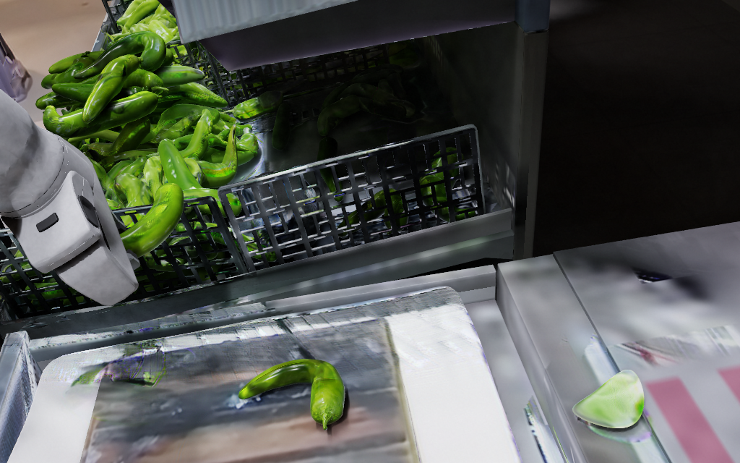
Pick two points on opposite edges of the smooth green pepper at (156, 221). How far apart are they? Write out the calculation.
Physical size ≈ 3.4 cm
Opposite edges: (146, 213), (170, 233)
Size in pixels = √((170 - 146)² + (233 - 213)²) = 31 px
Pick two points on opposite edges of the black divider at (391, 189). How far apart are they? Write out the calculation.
Physical size ≈ 35.7 cm
Opposite edges: (231, 229), (481, 167)
Size in pixels = √((481 - 231)² + (229 - 167)²) = 258 px
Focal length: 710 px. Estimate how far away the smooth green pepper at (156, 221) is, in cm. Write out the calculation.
Depth = focal length × physical size / size in pixels = 710 × 3.4 / 31 = 77.9 cm
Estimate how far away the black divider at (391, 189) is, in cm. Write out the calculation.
Depth = focal length × physical size / size in pixels = 710 × 35.7 / 258 = 98.2 cm
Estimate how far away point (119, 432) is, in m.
0.870
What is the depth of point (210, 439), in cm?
84.9
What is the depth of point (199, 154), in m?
1.207
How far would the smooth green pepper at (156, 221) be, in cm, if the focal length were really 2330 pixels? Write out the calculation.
Depth = focal length × physical size / size in pixels = 2330 × 3.4 / 31 = 255.5 cm
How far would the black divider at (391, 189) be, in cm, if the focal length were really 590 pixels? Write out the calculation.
Depth = focal length × physical size / size in pixels = 590 × 35.7 / 258 = 81.6 cm
